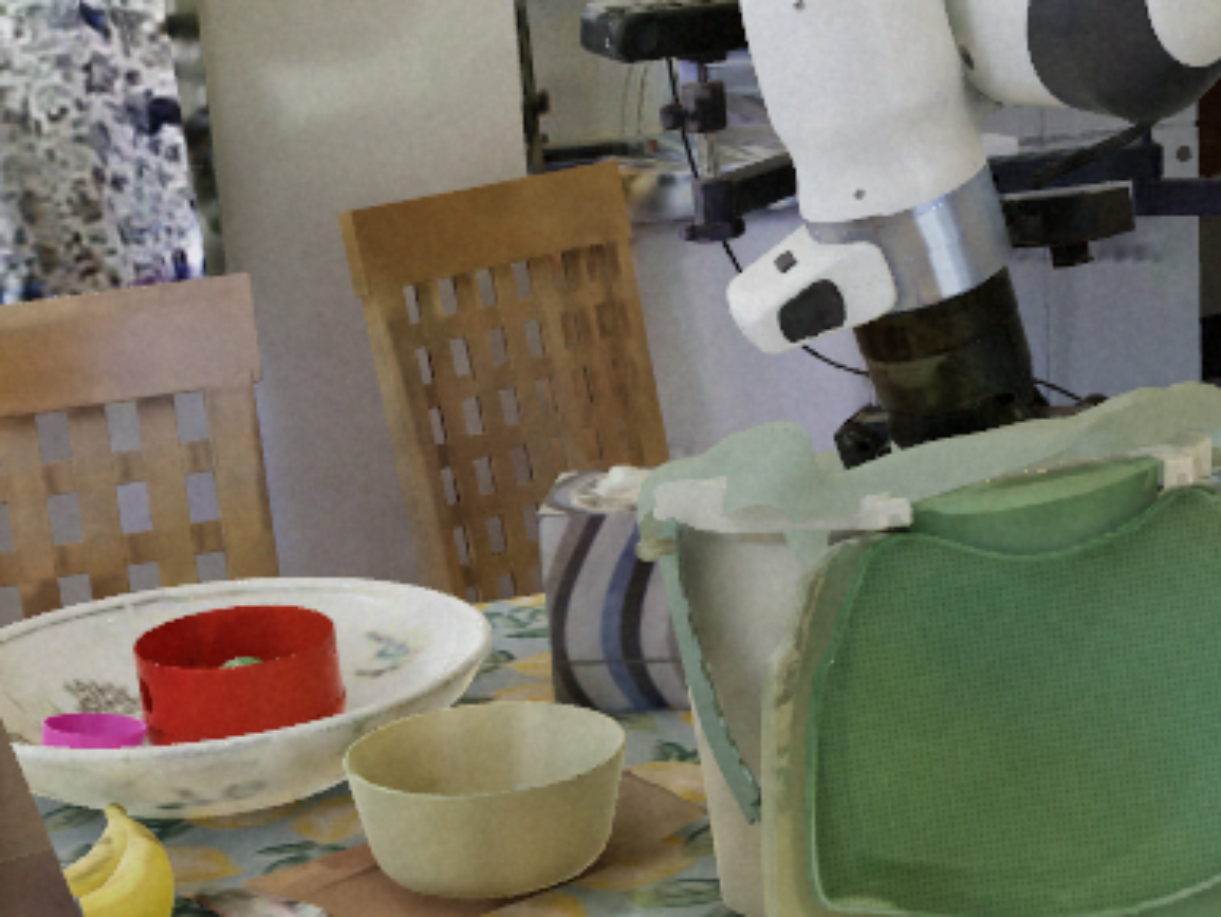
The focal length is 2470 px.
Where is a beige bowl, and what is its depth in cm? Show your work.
Position in the image: (436, 820)
Endpoints: (355, 799), (615, 799)
Size in the image = 615 - 355 = 260 px
Physical size ≈ 13.1 cm
Distance = focal length × physical size / size in the image = 2470 × 13.1 / 260 = 124.5 cm
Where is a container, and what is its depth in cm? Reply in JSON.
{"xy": [769, 471], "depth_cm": 104.5}
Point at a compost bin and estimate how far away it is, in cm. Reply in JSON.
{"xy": [1010, 740], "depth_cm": 106.7}
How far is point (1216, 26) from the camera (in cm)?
104.0
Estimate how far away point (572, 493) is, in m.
1.54
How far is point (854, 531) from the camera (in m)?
1.07
